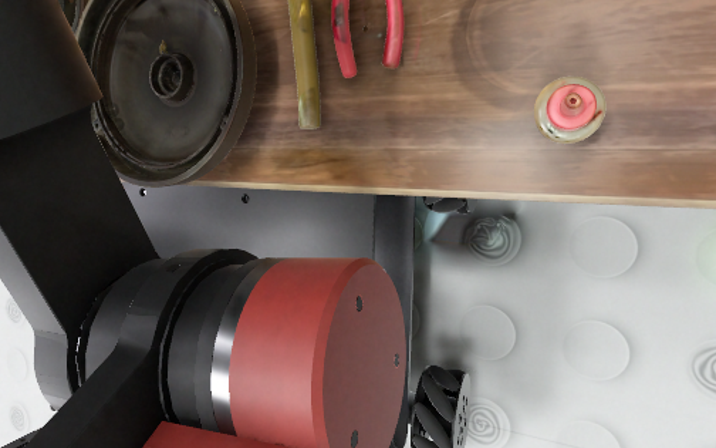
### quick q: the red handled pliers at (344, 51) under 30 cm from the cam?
no

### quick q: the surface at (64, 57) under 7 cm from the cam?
no

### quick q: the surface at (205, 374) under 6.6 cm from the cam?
no

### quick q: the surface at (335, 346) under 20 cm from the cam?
yes

